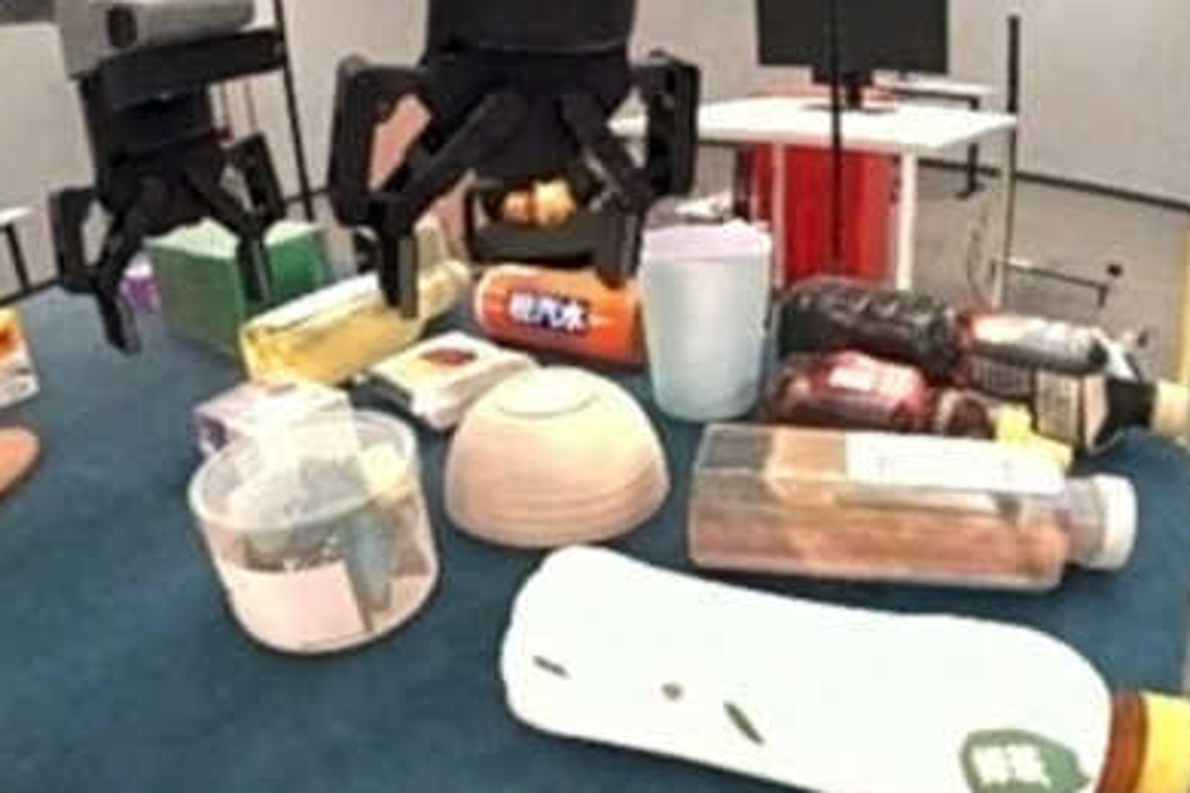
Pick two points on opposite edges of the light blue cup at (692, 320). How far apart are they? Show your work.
True size ≈ 6.9 cm
Opposite edges: (643, 320), (762, 320)
Apparent size = 762 - 643 = 119 px
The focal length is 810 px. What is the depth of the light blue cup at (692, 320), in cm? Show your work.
Depth = focal length · true size / apparent size = 810 · 6.9 / 119 = 47.0 cm
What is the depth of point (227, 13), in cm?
32.6
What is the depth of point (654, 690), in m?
0.236
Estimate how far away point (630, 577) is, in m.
0.261
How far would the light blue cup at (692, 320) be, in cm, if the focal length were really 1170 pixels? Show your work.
Depth = focal length · true size / apparent size = 1170 · 6.9 / 119 = 67.8 cm
